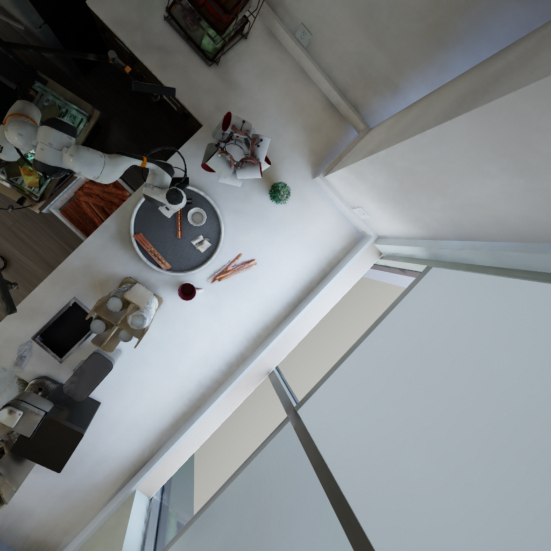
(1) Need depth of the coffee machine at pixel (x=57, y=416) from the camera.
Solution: 5.7 ft.
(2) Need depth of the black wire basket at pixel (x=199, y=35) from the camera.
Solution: 6.4 ft.
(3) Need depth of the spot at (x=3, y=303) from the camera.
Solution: 5.0 ft.
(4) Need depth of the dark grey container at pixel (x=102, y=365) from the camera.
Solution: 6.0 ft.
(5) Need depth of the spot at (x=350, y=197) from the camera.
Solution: 6.5 ft.
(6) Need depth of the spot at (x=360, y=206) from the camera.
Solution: 6.4 ft.
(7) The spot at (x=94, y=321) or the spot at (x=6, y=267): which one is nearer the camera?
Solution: The spot at (x=94, y=321).
